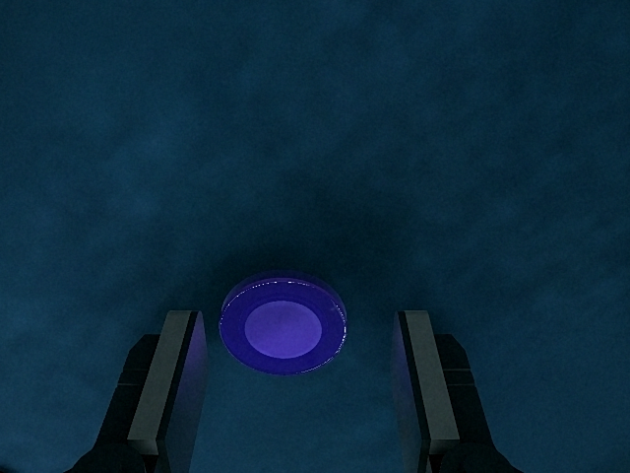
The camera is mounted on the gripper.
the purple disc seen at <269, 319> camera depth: 5.7 inches
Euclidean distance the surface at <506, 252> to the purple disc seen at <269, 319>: 2.2 inches
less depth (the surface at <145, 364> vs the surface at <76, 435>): the surface at <145, 364>
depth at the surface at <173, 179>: 5.2 inches
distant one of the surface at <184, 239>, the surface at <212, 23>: the surface at <184, 239>
